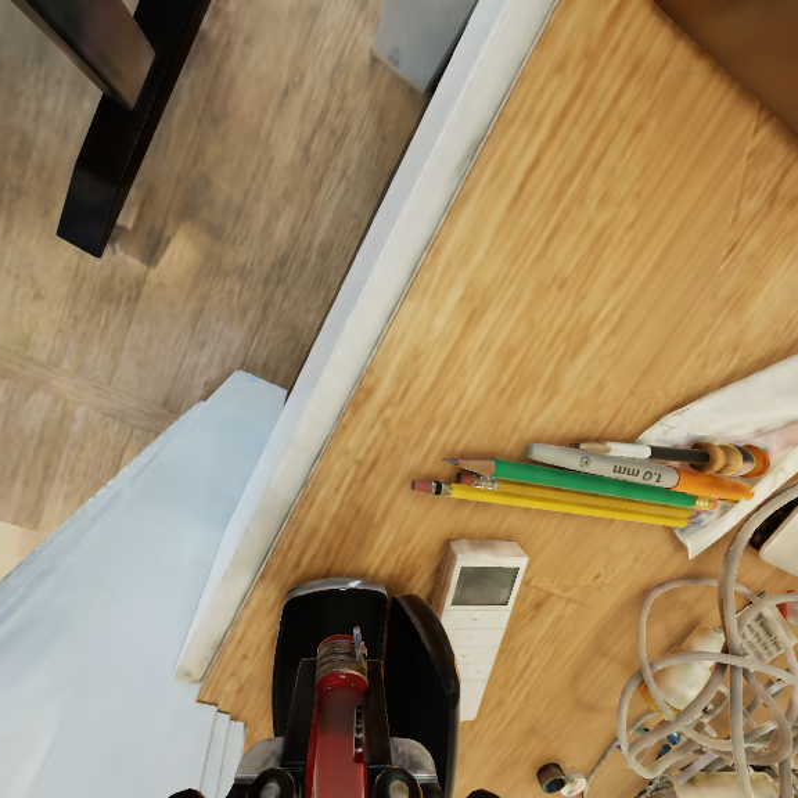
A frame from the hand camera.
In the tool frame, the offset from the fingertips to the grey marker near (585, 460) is 126 mm right, 72 mm up and 55 mm forward.
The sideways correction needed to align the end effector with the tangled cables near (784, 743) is 253 mm right.
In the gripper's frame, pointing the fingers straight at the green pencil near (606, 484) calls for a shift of 142 mm right and 58 mm up.
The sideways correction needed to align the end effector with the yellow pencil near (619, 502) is 156 mm right.
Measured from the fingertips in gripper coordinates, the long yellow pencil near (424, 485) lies 41 mm right, 60 mm up and 51 mm forward.
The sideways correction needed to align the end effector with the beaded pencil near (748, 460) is 216 mm right.
